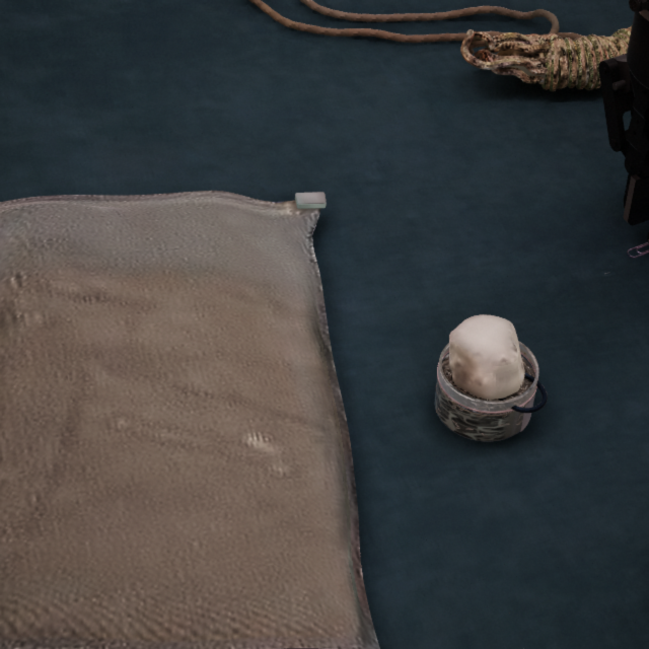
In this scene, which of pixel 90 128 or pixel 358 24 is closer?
pixel 90 128

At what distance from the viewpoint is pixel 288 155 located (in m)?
1.148

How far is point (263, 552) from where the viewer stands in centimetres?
87.3

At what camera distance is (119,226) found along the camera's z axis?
1030mm

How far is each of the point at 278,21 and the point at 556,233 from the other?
298 millimetres

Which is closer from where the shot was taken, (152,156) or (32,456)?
(32,456)

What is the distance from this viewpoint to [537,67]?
3.908 ft

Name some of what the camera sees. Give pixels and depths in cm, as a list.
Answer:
- round tub (446, 393): 95.6 cm

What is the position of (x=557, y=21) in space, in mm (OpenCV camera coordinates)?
(173, -226, 1243)

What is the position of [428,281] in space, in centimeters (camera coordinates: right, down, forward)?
(6.6, -2.7, 106.3)

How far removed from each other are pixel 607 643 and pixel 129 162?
47.5 cm

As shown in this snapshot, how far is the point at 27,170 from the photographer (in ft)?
3.689

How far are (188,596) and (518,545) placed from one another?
18.8 cm

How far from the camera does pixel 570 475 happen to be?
952 mm

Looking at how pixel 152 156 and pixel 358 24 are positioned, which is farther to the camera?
pixel 358 24

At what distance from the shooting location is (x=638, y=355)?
3.358 ft

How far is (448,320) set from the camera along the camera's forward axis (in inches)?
40.87

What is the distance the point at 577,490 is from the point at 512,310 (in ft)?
0.483
